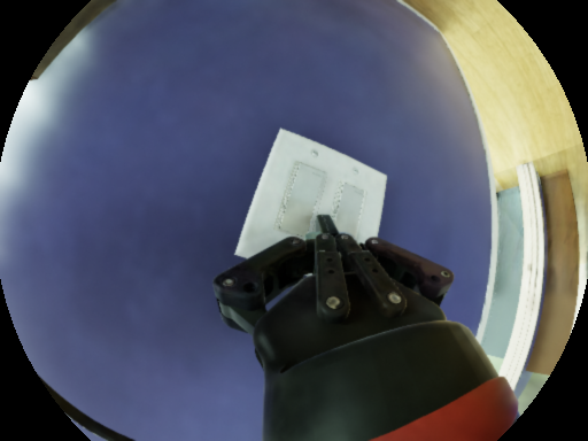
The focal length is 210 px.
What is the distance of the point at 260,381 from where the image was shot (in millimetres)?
151

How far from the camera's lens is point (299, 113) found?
200mm

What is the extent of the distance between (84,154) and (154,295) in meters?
0.168

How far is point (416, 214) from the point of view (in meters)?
0.228

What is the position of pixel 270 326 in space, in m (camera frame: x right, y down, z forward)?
(-0.008, 0.037, 0.066)

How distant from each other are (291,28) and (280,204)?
294mm

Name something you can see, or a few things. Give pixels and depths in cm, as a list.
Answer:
- rocker (303,186): 18.0 cm
- light switch (322,159): 19.1 cm

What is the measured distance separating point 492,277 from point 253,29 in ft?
2.140

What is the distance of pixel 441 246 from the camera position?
0.239 meters

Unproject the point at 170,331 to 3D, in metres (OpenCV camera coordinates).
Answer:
(-0.106, 0.095, 0.137)

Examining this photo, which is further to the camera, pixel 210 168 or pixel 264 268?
pixel 210 168

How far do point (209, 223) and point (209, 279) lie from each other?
1.83 inches

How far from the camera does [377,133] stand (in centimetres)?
22.8

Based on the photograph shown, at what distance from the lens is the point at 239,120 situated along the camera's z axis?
7.11 inches

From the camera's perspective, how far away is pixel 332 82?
0.222m

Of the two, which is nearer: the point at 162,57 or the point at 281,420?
the point at 281,420

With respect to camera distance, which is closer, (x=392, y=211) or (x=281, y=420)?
(x=281, y=420)

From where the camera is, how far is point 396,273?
108 mm
